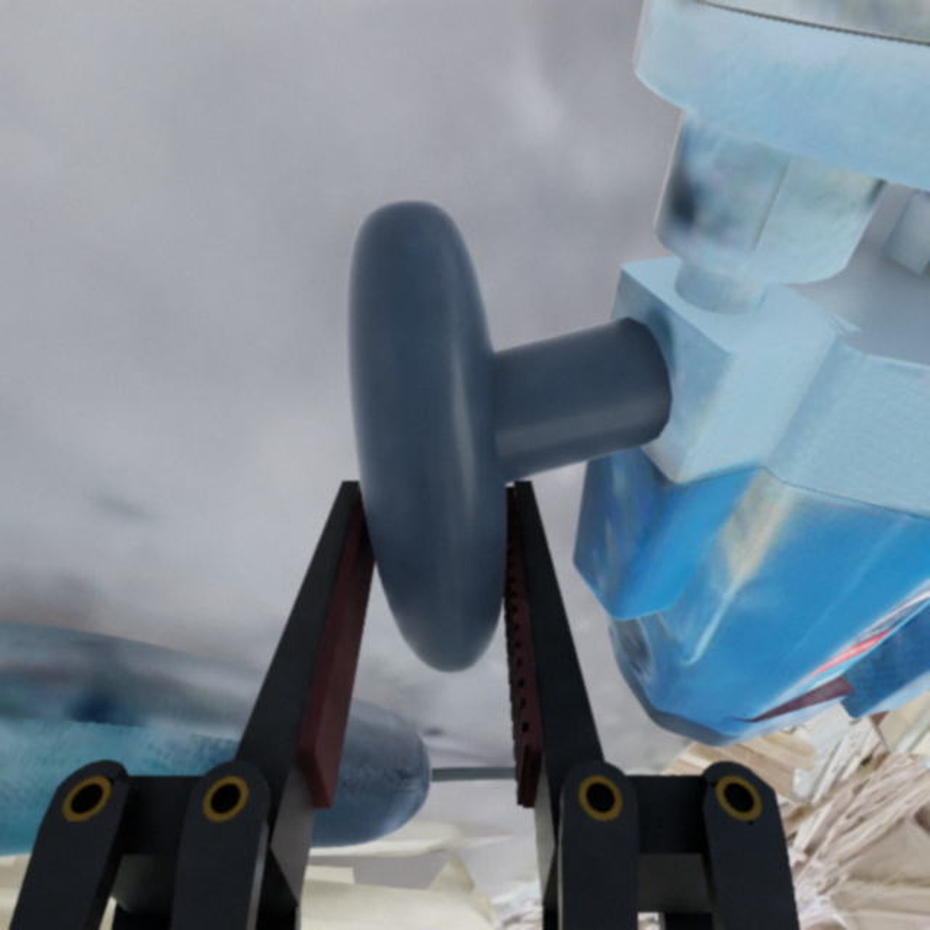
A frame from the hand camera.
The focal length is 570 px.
For alignment with the dark grey cord, the direction of travel is right.
The remaining forward travel before the fingers are even with the dark grey cord is 50 mm.
